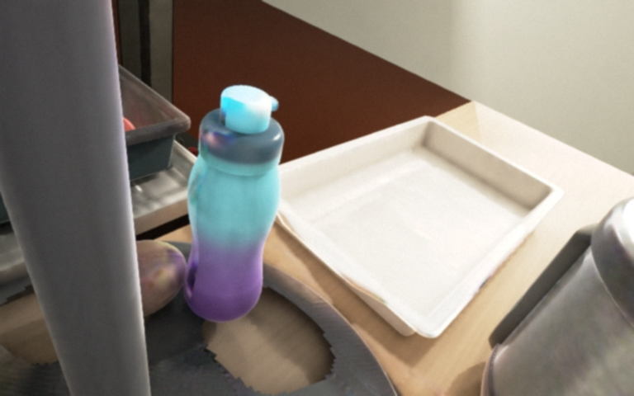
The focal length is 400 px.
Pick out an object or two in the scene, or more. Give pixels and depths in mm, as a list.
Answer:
- white tray (418,245): 592 mm

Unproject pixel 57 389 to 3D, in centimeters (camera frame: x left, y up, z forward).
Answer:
(20.4, -15.1, 31.0)

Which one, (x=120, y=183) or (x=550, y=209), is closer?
(x=120, y=183)

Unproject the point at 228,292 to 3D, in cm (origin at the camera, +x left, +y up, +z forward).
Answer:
(8.1, -8.6, 36.0)

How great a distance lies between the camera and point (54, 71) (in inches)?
3.98

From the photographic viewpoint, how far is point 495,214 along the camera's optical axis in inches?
27.96

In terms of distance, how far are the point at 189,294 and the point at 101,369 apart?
193 mm

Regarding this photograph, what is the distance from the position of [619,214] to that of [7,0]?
369 mm

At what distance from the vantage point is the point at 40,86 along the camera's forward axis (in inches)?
3.99

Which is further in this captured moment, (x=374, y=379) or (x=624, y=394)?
(x=374, y=379)

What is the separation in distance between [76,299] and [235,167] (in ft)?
0.487

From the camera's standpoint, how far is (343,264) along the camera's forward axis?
0.449 m

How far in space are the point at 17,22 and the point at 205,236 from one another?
0.240 m

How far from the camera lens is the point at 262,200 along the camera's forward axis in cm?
30.5

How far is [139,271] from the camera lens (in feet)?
1.153

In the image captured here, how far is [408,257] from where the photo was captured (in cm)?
56.5

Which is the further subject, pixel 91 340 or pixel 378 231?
pixel 378 231

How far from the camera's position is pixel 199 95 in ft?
8.366
